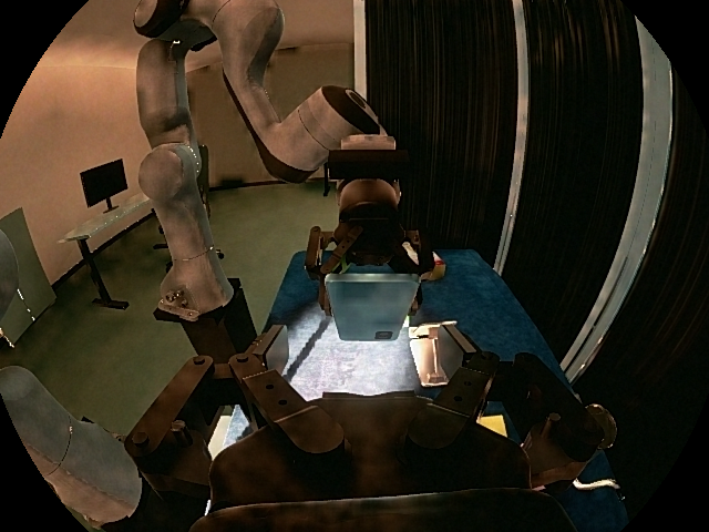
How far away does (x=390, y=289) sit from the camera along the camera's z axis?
208 mm

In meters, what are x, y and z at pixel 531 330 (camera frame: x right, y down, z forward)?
(0.407, 0.149, 0.489)

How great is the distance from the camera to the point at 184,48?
11.74 inches

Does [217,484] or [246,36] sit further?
[246,36]

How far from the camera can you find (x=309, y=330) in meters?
0.526

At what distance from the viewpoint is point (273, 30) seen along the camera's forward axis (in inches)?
10.27

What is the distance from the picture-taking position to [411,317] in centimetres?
55.7

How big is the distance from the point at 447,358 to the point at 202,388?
0.371ft

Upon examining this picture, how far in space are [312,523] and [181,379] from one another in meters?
0.083

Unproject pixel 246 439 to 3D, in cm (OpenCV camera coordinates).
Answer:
(-2.9, 4.7, 5.5)

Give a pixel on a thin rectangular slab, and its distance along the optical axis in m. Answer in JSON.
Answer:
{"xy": [370, 319], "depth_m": 0.265}

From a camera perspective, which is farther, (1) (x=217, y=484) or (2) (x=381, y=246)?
(2) (x=381, y=246)

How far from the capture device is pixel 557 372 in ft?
1.236

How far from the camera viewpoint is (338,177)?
0.283m

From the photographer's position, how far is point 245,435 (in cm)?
31.5

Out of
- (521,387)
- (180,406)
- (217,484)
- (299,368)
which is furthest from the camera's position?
(299,368)

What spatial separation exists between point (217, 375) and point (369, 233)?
0.761 ft

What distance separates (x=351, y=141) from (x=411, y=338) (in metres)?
0.387
